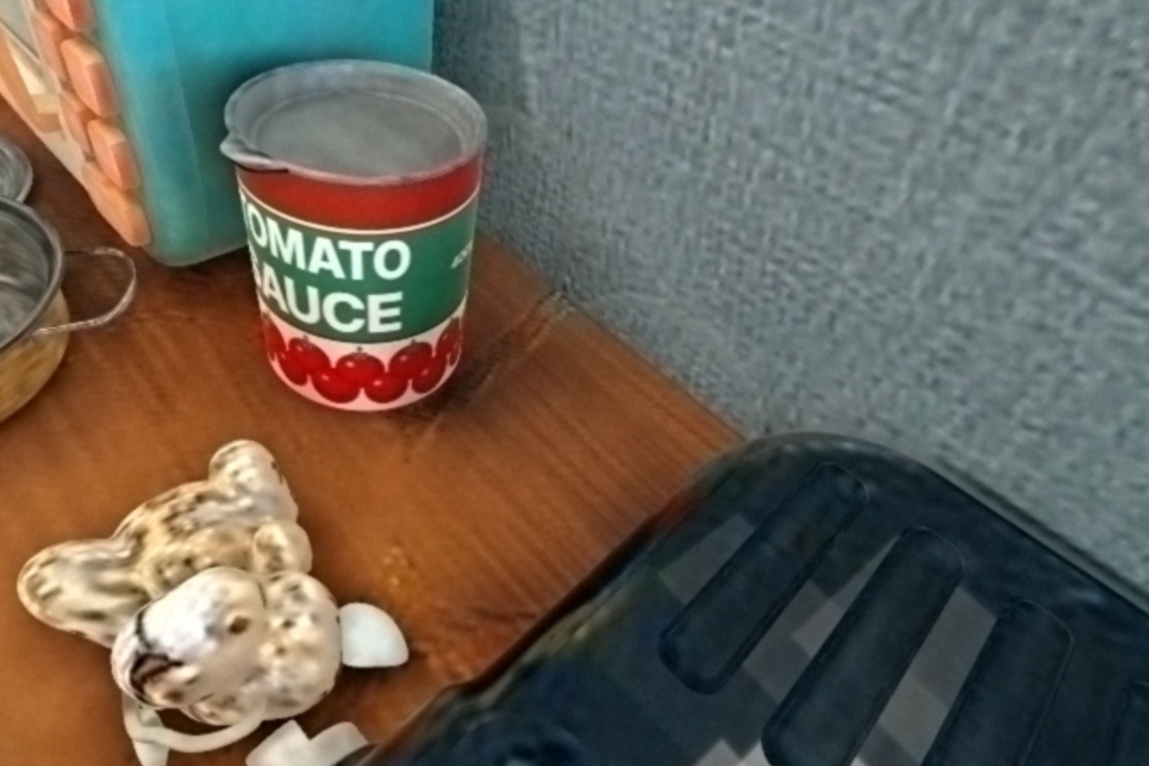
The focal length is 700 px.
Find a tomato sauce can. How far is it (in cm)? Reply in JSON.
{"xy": [355, 288], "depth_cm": 18.2}
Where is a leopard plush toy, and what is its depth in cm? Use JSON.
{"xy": [227, 626], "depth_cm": 13.4}
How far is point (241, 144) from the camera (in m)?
0.163
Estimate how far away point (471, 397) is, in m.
0.229
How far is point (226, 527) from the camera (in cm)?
15.6
